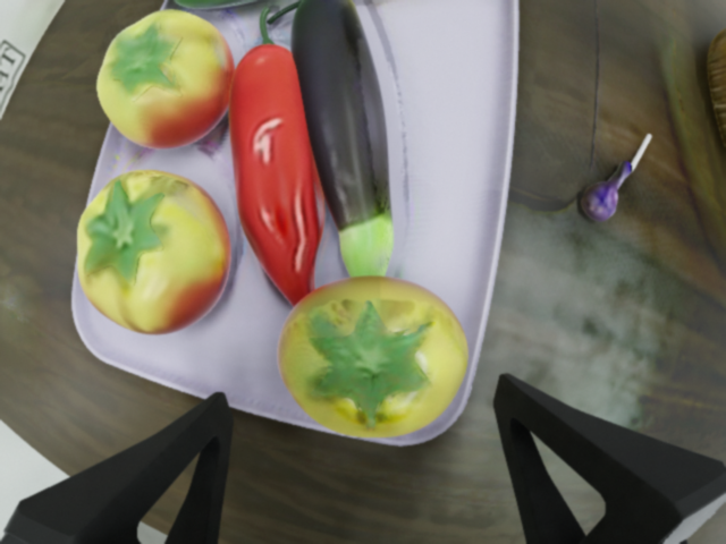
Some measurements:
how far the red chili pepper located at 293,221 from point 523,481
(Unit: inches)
4.9
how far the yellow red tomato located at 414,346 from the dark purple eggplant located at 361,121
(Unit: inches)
3.6
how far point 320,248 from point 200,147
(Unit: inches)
3.4
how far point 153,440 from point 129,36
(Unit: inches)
6.3
